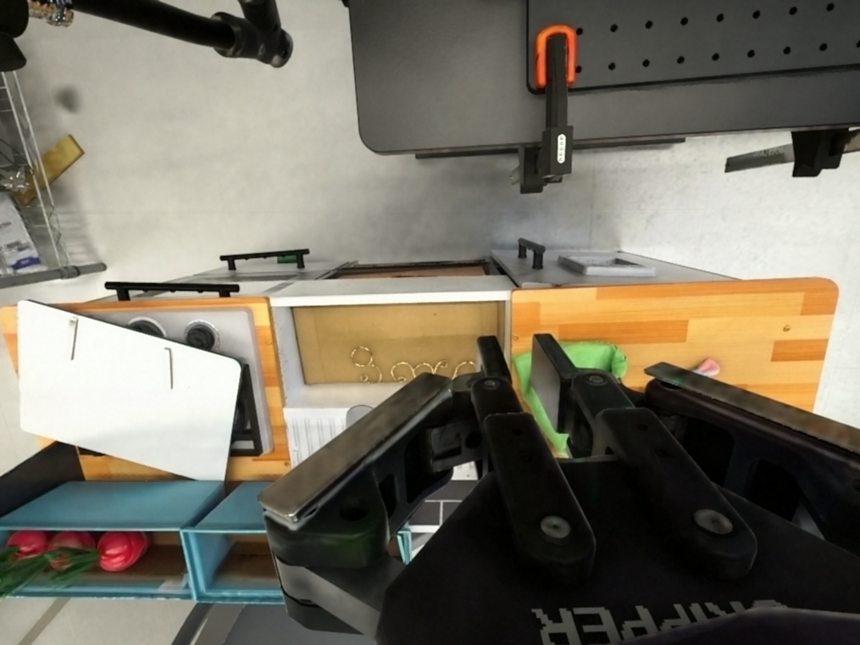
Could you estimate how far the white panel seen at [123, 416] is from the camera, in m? 0.594 metres
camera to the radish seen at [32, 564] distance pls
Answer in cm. 49.0 centimetres
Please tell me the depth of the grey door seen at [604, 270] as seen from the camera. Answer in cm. 64.5 centimetres
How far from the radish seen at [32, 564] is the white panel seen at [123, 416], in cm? 18.4 centimetres
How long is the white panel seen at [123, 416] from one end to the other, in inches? 11.9 inches
